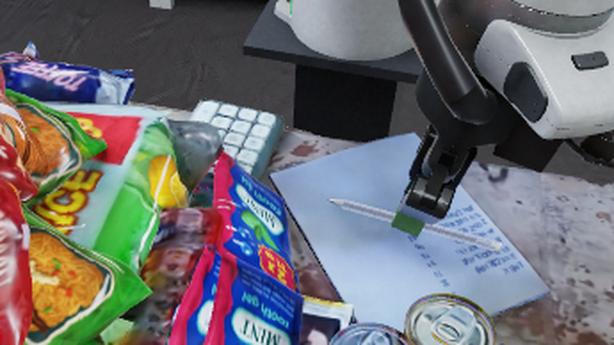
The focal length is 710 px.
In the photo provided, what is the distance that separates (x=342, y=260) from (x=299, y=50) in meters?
0.276

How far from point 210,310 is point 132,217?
8.5 centimetres

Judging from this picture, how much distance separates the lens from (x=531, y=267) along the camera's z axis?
57.9 centimetres

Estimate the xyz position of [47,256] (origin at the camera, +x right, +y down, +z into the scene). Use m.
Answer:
(-0.151, 0.049, 0.394)

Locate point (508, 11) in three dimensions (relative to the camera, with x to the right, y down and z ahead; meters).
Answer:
(0.103, -0.083, 0.392)

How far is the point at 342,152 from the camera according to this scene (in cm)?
66.3

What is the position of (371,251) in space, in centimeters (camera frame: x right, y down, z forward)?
(5.1, 6.5, 58.4)

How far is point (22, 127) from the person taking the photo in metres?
0.460

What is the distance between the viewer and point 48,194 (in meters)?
0.458

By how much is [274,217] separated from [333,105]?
0.320m

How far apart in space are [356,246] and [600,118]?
0.801 ft

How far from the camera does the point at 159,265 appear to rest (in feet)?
1.534

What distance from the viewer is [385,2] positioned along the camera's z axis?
0.725 m

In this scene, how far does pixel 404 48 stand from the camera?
764 millimetres

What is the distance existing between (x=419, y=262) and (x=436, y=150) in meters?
0.136

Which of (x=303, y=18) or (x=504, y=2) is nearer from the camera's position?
(x=504, y=2)

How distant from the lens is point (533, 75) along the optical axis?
38.7 centimetres

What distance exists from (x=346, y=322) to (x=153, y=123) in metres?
0.207

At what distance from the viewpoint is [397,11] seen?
736 mm
